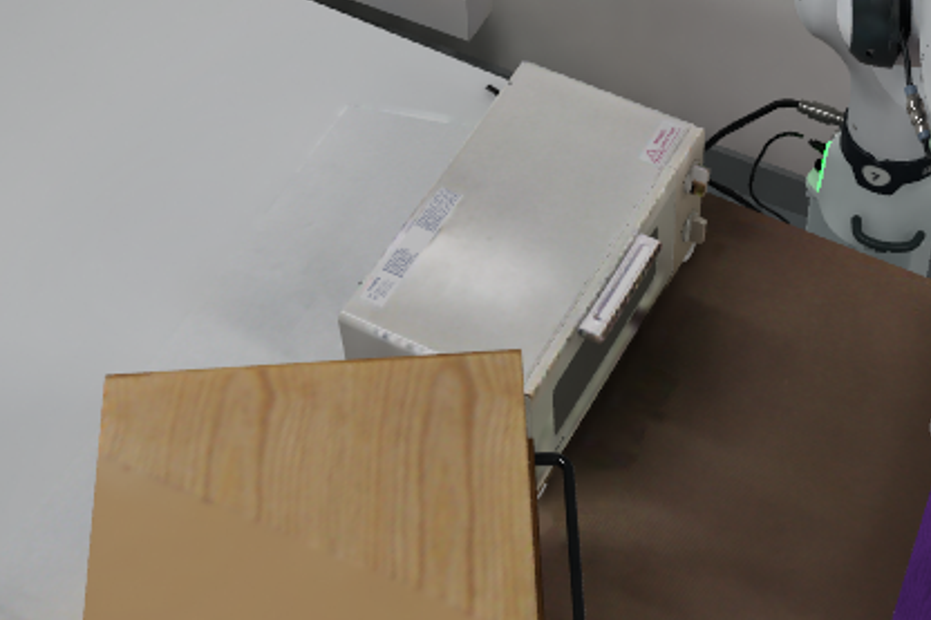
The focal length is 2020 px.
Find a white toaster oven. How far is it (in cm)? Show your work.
Location: (594, 166)
Endpoints: (432, 183), (644, 323)
Span in the image = √((644 - 432)² + (323 - 183)²) = 254 px
Real span ≈ 26.6 cm
Depth = focal length · real span / span in the image = 2020 · 26.6 / 254 = 211.5 cm
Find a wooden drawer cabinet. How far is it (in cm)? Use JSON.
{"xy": [251, 580], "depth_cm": 154.8}
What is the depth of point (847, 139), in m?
2.233
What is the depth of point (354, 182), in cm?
221.5
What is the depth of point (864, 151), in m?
2.216
